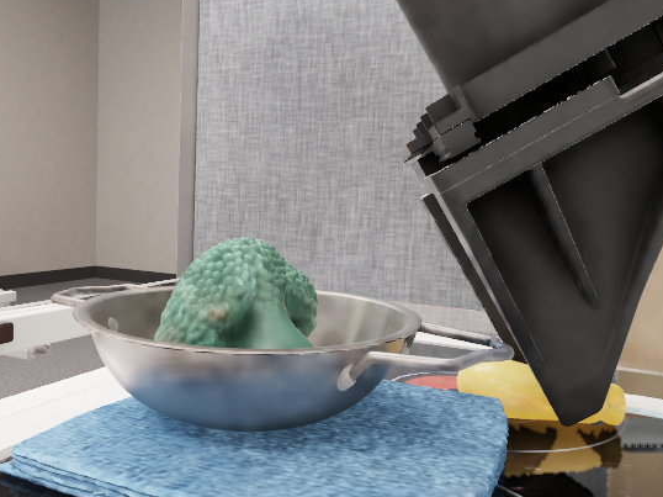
Depth of the metal container seen at (371, 334) from the viewer?
205 millimeters
Depth of point (625, 174) from the viewer?
175 millimeters
Depth of point (415, 24) from the viewer?
199 millimeters
Depth of point (645, 422) from the viewer?
217 millimeters
Depth of point (285, 160) from the viewer?
498 millimeters
Depth of point (436, 369) from the viewer?
139 millimeters
